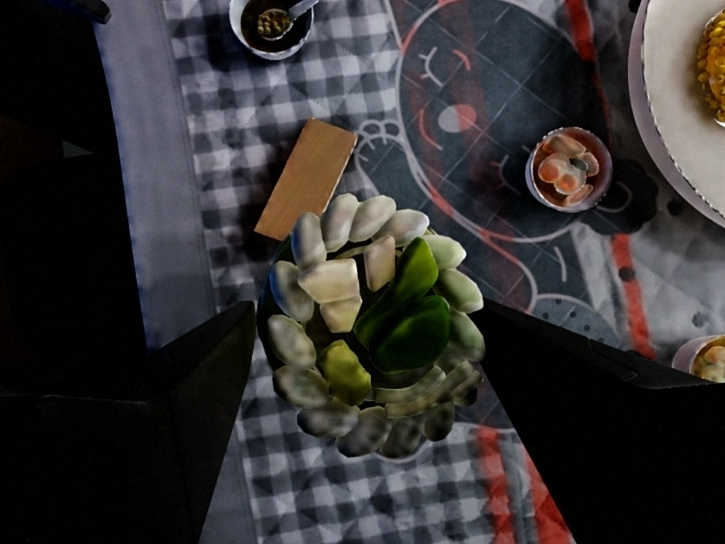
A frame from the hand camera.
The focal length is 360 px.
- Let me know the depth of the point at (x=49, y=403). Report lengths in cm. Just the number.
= 3.5
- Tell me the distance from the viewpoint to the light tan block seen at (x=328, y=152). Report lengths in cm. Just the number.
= 17.9
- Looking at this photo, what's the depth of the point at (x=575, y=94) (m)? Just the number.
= 0.206
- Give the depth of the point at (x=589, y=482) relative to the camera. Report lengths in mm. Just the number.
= 75
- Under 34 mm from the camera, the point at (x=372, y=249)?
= no
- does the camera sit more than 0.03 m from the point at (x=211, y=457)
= yes
